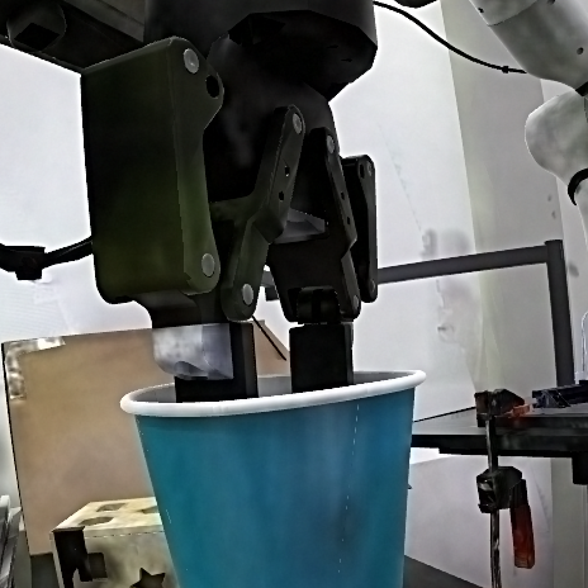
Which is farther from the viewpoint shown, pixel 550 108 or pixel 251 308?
pixel 550 108

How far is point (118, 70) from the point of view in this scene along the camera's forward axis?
5.63 inches

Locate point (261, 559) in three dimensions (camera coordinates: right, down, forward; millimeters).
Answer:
(-9, 67, 158)

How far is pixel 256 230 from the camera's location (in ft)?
0.554

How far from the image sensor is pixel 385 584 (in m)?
0.174

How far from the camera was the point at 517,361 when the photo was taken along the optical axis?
1742 millimetres

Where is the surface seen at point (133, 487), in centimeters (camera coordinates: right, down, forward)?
(-25.1, 29.2, 96.7)

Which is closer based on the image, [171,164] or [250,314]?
[171,164]

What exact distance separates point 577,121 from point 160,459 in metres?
0.753

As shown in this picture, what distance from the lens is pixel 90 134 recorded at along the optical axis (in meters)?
0.148

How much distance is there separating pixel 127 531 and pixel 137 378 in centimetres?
52.8

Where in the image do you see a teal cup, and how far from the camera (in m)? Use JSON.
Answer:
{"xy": [279, 573], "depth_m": 0.158}

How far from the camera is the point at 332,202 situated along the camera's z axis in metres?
0.212

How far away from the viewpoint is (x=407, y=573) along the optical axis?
757mm

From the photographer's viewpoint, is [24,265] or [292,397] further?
[24,265]

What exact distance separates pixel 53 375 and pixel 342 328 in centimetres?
94.0

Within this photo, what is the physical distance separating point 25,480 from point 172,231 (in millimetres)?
918

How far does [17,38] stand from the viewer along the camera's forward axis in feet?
0.716
